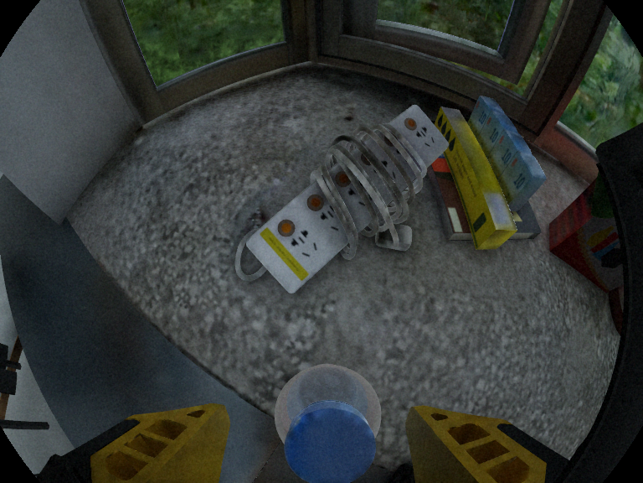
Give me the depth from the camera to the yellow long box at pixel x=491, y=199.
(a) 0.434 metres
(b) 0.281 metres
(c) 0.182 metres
(b) 0.281 metres
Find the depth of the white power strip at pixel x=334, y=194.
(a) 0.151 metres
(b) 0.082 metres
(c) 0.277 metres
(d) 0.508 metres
(c) 0.277 metres
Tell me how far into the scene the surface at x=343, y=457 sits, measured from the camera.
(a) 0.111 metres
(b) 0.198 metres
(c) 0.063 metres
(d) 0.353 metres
(c) 0.063 metres
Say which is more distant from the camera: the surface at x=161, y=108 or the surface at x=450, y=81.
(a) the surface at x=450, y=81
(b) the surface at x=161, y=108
(b) the surface at x=161, y=108
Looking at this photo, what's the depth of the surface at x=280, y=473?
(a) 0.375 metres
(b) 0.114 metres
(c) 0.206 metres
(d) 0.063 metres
(c) 0.206 metres
